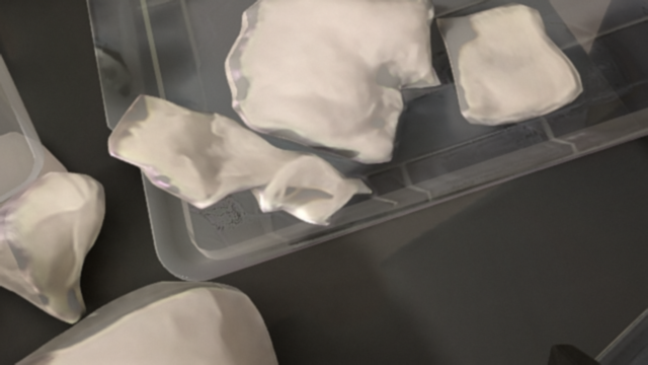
Let me check the distance from the cream-white square block seen at (x=519, y=65) to the point at (x=413, y=224).
A: 100 mm
B: 29 mm
C: 54 mm
D: 16 mm
A
Pick the nearer of the point at (x=402, y=48) and the point at (x=217, y=331).
A: the point at (x=402, y=48)
B: the point at (x=217, y=331)
B
What distance is there between the point at (x=277, y=14) and the point at (x=217, y=331)?
A: 826 mm
B: 382 mm
C: 176 mm
D: 81 mm
C
please estimate depth for the cream-white square block seen at (x=519, y=65)
A: 369 mm
B: 717 mm
C: 97 mm
D: 189 mm
A
Depth reading at the point at (x=413, y=224)?
A: 231 mm
B: 380 mm
B
Which is the far one, the point at (x=192, y=284) or the point at (x=277, y=14)?
A: the point at (x=192, y=284)
B: the point at (x=277, y=14)
B
In this image, which is closer: the point at (x=140, y=352) or the point at (x=18, y=321)?
A: the point at (x=140, y=352)
B: the point at (x=18, y=321)
A
